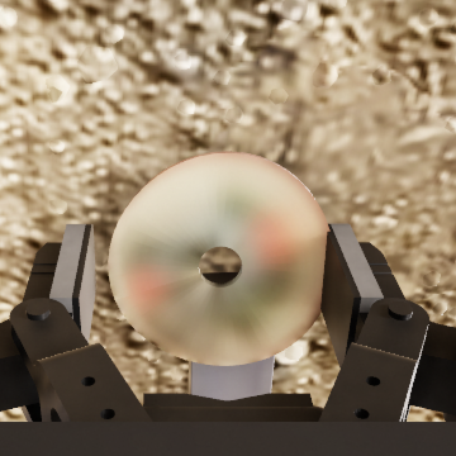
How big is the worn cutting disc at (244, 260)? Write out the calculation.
Physical span ~ 5.6 cm
Edges: (110, 245), (324, 269)
Span in the image = sqrt((324 - 110)**2 + (269 - 245)**2) = 215 px
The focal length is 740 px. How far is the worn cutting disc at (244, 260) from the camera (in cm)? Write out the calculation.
Distance from the camera = focal length * physical span / span in the image = 740 * 5.6 / 215 = 19.3 cm
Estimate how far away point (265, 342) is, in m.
0.201
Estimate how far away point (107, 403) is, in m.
0.125
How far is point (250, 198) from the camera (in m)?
0.186
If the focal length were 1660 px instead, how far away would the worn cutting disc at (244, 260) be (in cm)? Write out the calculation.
Distance from the camera = focal length * physical span / span in the image = 1660 * 5.6 / 215 = 43.2 cm
